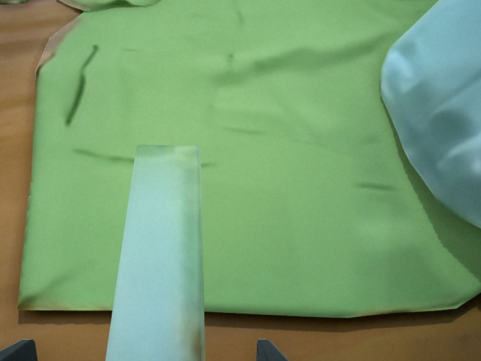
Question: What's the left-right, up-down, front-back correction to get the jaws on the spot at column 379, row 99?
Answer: Right by 12.6 centimeters, then up by 6.6 centimeters, then forward by 13.4 centimeters.

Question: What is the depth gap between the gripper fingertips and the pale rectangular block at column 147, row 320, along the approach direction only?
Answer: 2.1 centimeters.

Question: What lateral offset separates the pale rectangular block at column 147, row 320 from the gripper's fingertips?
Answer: Left by 0.4 centimeters.

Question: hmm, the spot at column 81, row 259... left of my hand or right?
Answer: Left.

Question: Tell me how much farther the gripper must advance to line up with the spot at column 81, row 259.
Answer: 6.0 centimeters.

